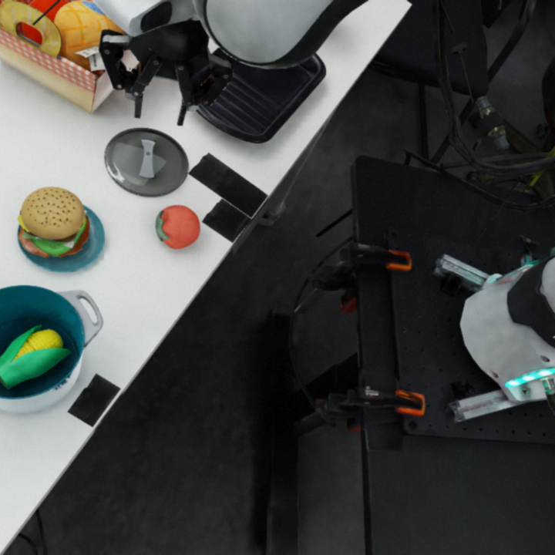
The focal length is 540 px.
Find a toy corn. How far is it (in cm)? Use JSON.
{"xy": [29, 351], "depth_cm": 54.9}
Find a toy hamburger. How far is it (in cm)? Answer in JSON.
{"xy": [40, 219], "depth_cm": 58.5}
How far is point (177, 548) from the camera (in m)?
1.236
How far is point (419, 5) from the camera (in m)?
1.667
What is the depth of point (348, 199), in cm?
184.0
